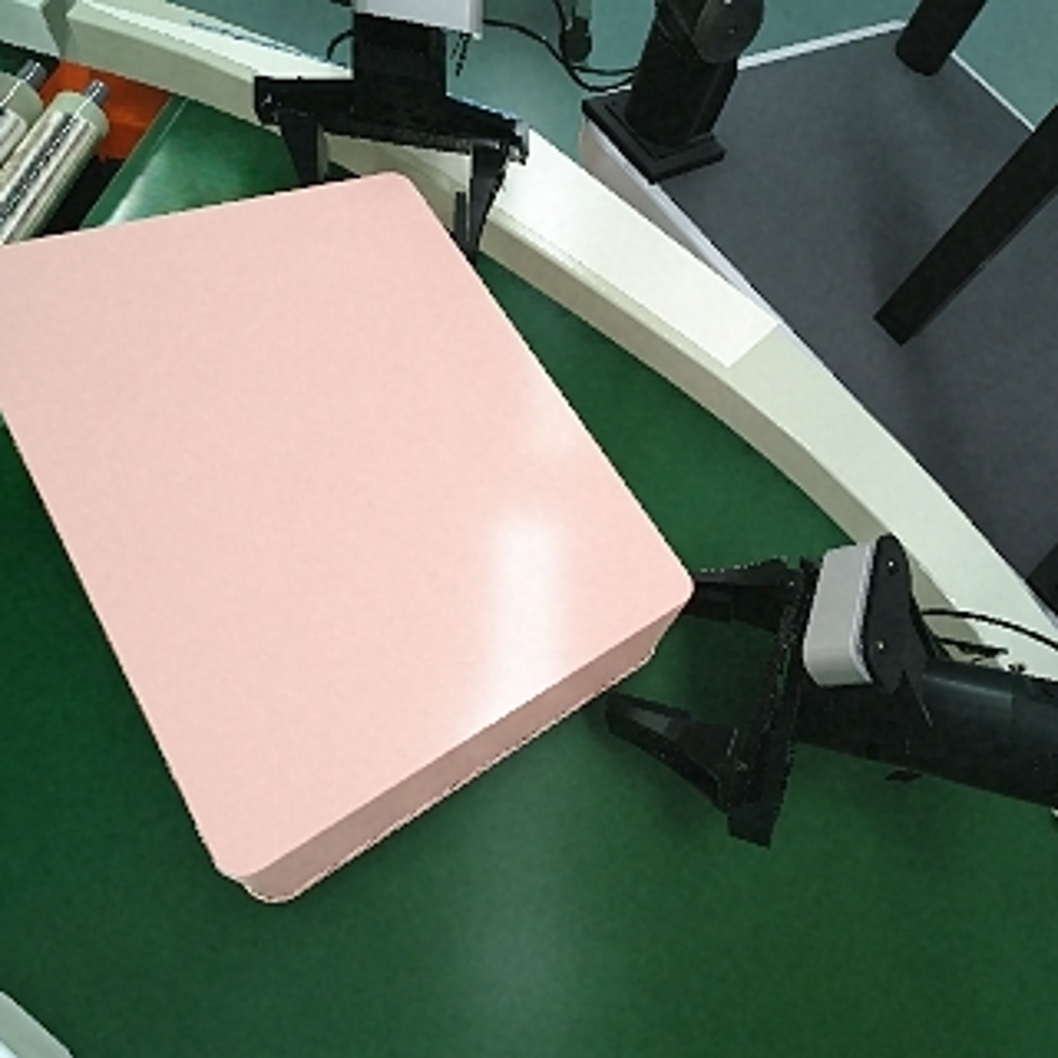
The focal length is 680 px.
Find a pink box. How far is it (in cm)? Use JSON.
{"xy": [332, 550], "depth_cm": 28.2}
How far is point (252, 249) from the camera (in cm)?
33.4
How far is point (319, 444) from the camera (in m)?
0.301
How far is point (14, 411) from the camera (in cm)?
27.0
